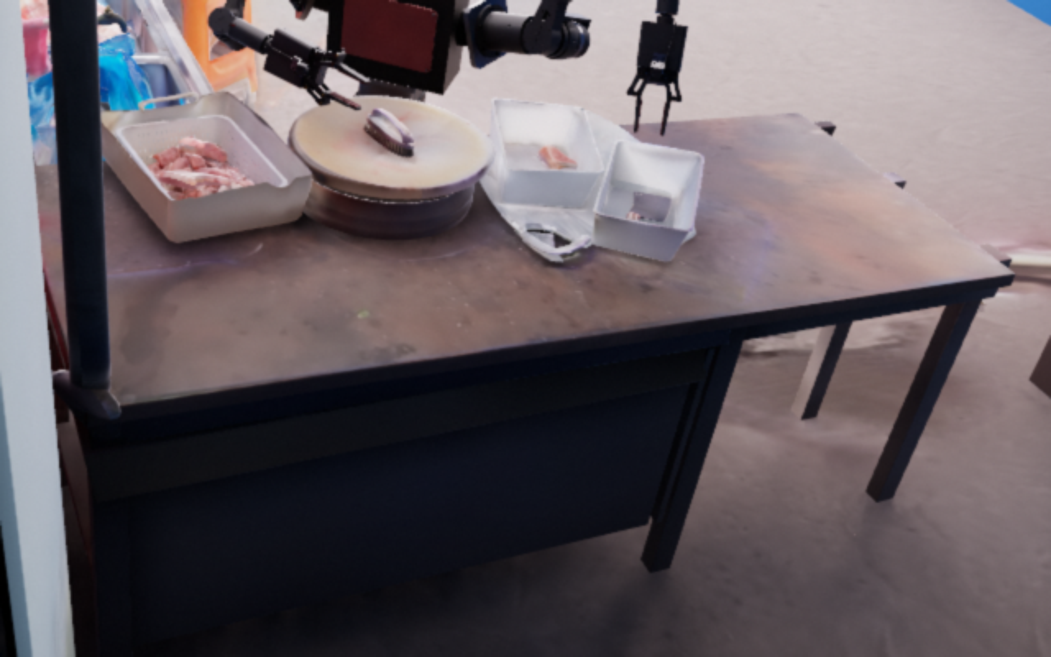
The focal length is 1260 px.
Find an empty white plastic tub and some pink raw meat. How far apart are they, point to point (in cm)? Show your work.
Empty white plastic tub: at (616, 230), depth ≈ 262.7 cm
Pink raw meat: at (179, 176), depth ≈ 248.6 cm
Gap in the image plane ≈ 88.0 cm
Depth gap = 262.7 - 248.6 = 14.1 cm
Total distance = √(gap in the image plane² + depth gap²) = √(88.0² + 14.1²) = 89.1 cm
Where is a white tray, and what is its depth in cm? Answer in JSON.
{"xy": [519, 173], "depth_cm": 269.5}
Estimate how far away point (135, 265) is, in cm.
235.5
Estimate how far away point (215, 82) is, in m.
4.347
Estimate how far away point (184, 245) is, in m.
2.435
